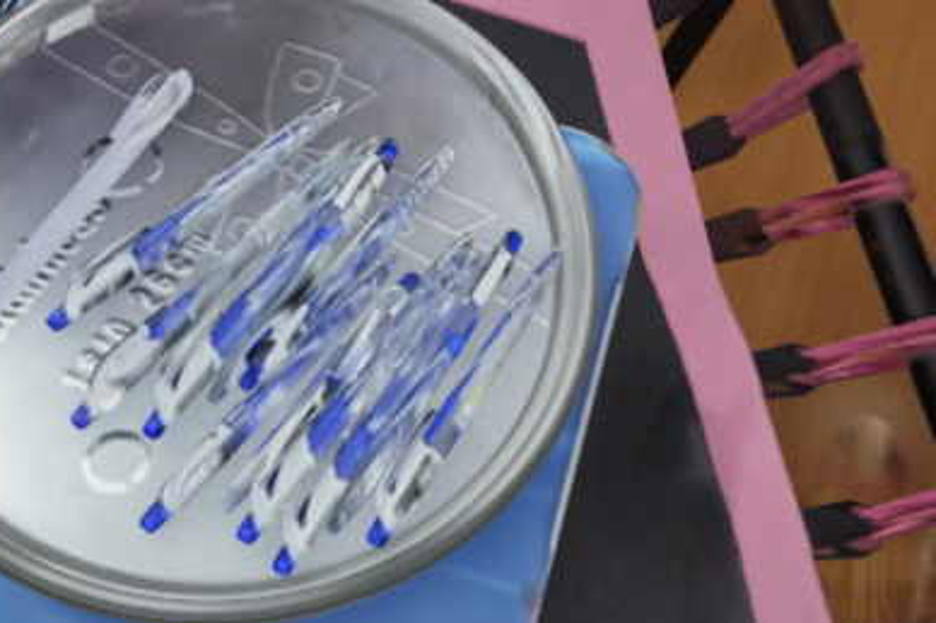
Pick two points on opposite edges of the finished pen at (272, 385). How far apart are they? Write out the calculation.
True size ≈ 12.7 cm
Edges: (144, 529), (395, 250)
Apparent size = √((395 - 144)² + (529 - 250)²) = 375 px
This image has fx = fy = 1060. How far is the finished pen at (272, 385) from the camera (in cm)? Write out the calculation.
Distance = focal length · true size / apparent size = 1060 · 12.7 / 375 = 35.9 cm
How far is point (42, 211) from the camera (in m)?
0.384
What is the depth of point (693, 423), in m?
0.562
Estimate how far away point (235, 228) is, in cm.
38.3
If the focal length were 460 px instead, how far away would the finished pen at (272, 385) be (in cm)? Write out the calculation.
Distance = focal length · true size / apparent size = 460 · 12.7 / 375 = 15.6 cm
